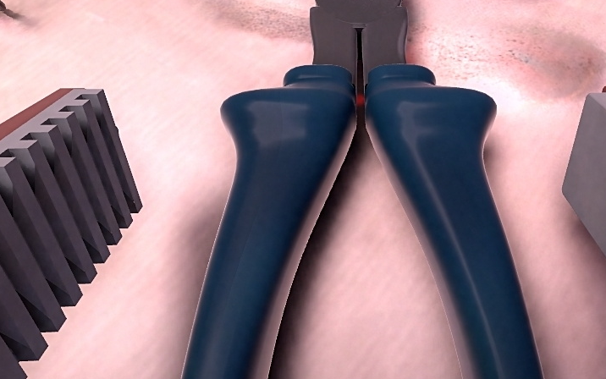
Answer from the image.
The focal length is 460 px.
**What is the depth value of the blue handled pliers seen at [261, 233]? Use millimetres. Spell it out.**
seventy-five millimetres

**farther from camera: point [399, 108] or point [169, 140]?**
point [169, 140]

**what depth is point [65, 94] at
Use millimetres. Spell it out.**
seventy-one millimetres

**Report the point-to-point distance between the blue handled pliers seen at [261, 233] and point [399, 108]. Use millimetres. Spell it out.**
thirty-two millimetres

